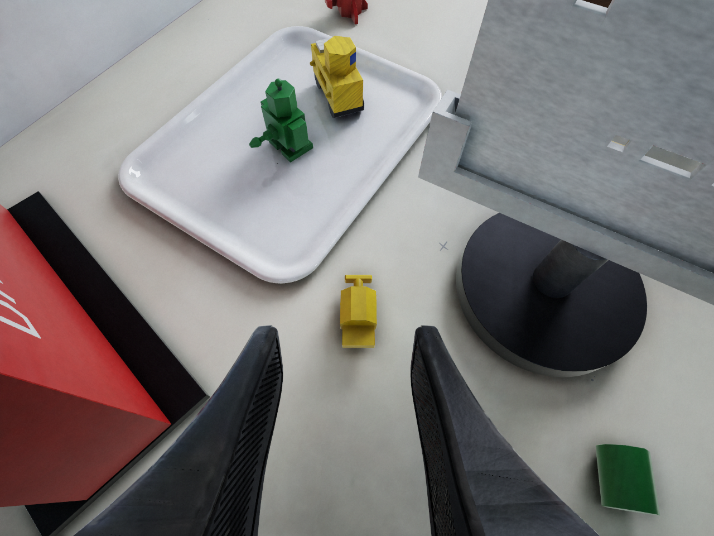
Q: How far is the moon buggy at x=339, y=91 from me, looking through this camera? Measure in meters. A rough figure will do. Format: JSON
A: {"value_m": 0.35}
Q: How far is the green cylinder at x=636, y=494 from me, looking through this camera? Measure in meters. A rough figure will do. Format: JSON
A: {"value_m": 0.22}
Q: How far is the stand at x=516, y=302 from me, looking through this camera? Measure in meters. A rough figure will do. Format: JSON
A: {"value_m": 0.28}
Q: How far is the spot at pixel x=551, y=315 from me, looking through this camera? Measure in meters. A rough figure will do. Format: JSON
A: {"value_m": 0.28}
Q: How far is the spot at pixel x=148, y=6 from me, looking through this camera? Measure in meters. A rough figure will do. Format: JSON
A: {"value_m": 0.42}
Q: How far is the spot at pixel x=481, y=39 from me, looking through this camera? Measure in meters. A rough figure will do. Format: JSON
A: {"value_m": 0.18}
Q: the depth at the spot at pixel x=622, y=205? Measure in meters. A rough figure will do. Format: JSON
A: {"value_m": 0.21}
Q: How much farther from the camera is the spot at pixel x=627, y=257 than the spot at pixel x=556, y=510? Measure in meters. A rough figure will do. Format: JSON
A: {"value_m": 0.15}
